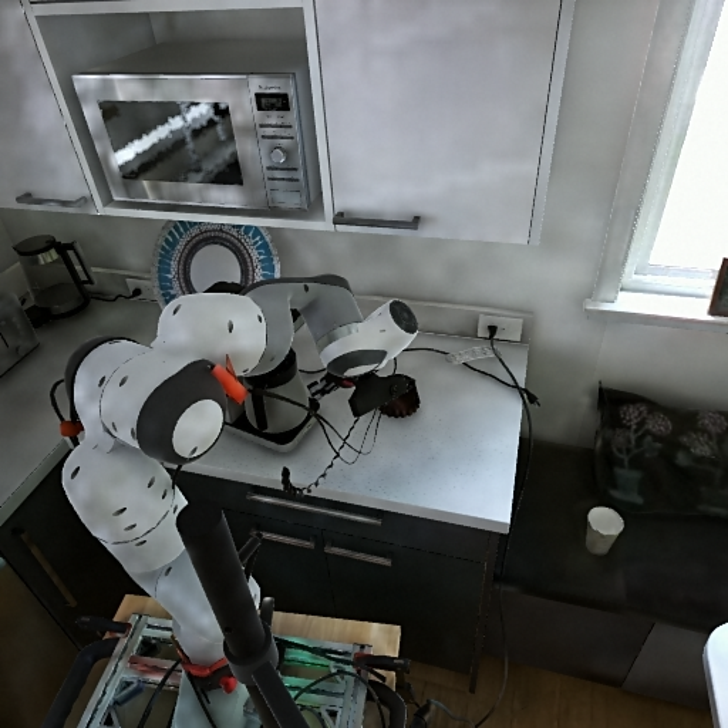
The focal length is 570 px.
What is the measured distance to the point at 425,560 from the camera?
1.399 meters

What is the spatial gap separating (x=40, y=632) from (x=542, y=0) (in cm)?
179.8

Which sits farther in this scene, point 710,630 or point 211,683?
point 710,630

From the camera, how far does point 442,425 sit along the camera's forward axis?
1.425 meters

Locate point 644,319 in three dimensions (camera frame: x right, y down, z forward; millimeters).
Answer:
(752, -120, 1521)

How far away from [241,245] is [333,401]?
0.559m

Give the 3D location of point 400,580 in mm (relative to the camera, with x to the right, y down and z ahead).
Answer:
(95, 568, 1490)

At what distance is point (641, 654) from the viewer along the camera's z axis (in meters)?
1.608

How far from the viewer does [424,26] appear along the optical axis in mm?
917

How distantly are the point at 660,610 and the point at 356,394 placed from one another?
1009 millimetres

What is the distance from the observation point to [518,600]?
1611 mm

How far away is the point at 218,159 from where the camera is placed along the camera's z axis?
117.5 centimetres

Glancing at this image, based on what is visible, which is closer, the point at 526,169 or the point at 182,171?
the point at 526,169

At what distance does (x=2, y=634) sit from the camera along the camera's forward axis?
137.7cm

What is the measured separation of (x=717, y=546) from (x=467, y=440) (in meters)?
0.789

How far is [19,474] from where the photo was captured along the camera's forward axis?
1.384 metres

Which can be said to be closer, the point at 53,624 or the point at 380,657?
the point at 380,657
